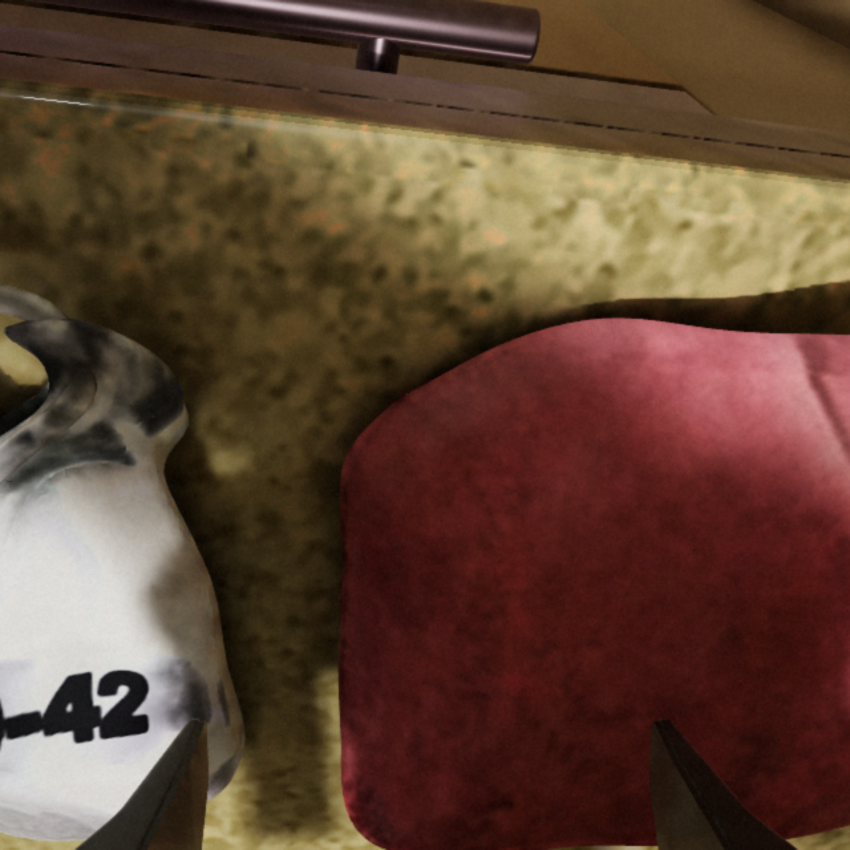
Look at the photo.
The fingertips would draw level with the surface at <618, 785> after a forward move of 1.4 inches.
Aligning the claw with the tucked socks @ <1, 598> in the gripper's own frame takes 2.8 inches to the left and 1.0 inches up.
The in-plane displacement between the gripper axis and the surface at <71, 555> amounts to 2.4 inches to the left and 1.3 inches up.
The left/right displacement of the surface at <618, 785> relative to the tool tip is 1.6 inches to the right.
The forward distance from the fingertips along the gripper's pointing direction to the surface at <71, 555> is 0.3 inches.
